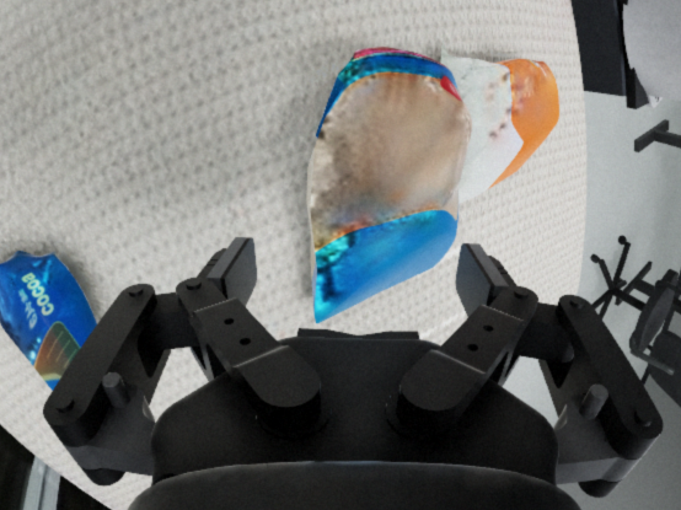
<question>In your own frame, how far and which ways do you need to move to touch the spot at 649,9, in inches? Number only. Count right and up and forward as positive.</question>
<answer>(+12, +8, +7)</answer>
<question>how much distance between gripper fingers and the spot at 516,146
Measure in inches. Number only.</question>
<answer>6</answer>
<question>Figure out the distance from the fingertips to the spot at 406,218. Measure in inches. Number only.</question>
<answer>2</answer>
